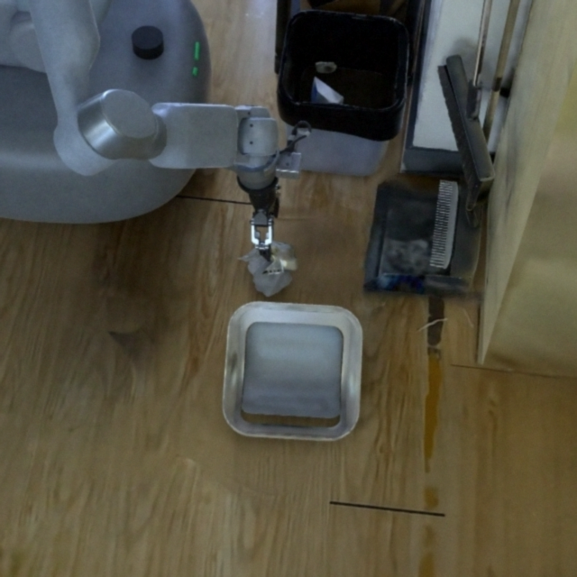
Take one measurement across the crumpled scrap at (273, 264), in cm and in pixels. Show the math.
Actual size ≈ 9.4 cm
Edges: (253, 277), (294, 253)
Apparent size = sqrt((294 - 253)^2 + (277 - 253)^2) = 48 px
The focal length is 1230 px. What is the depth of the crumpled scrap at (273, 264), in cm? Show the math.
Distance = focal length * actual size / apparent size = 1230 * 9.4 / 48 = 240.9 cm
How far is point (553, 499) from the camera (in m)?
2.177
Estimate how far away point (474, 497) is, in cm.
217.5
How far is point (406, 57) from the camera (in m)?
2.400
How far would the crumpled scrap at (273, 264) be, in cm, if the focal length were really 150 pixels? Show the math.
Distance = focal length * actual size / apparent size = 150 * 9.4 / 48 = 29.4 cm
